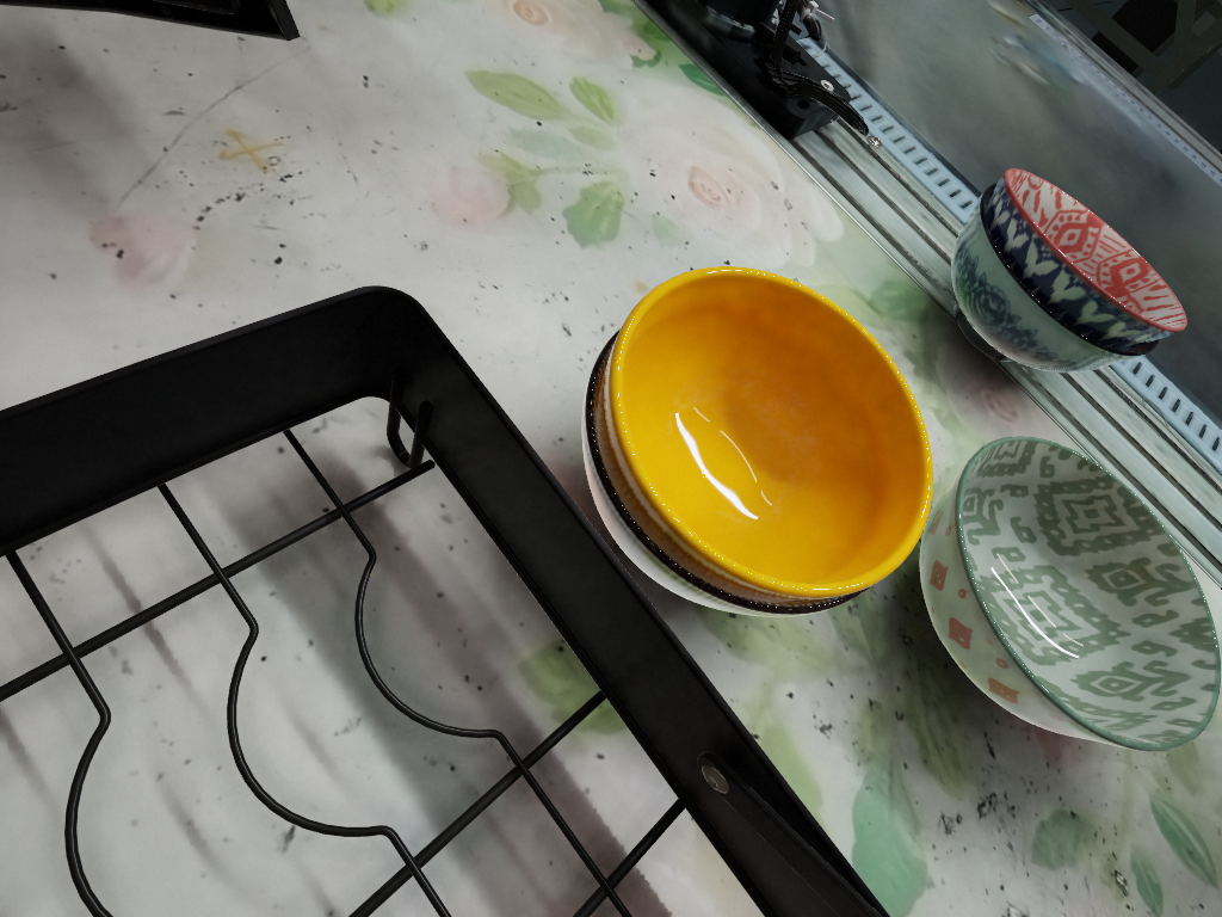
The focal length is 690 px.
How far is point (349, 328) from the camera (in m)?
0.189
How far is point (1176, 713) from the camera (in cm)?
24.5
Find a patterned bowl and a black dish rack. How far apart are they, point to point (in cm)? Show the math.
Patterned bowl: pixel (1130, 291), depth ≈ 38.3 cm
Black dish rack: pixel (84, 430), depth ≈ 15.5 cm
Gap across the image ≈ 41.5 cm
Depth gap = 38.3 - 15.5 = 22.8 cm
Straight-line distance = √(gap across the image² + depth gap²) = √(41.5² + 22.8²) = 47.4 cm
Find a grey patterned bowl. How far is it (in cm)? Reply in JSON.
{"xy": [1050, 590], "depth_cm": 30.1}
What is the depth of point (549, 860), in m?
0.202
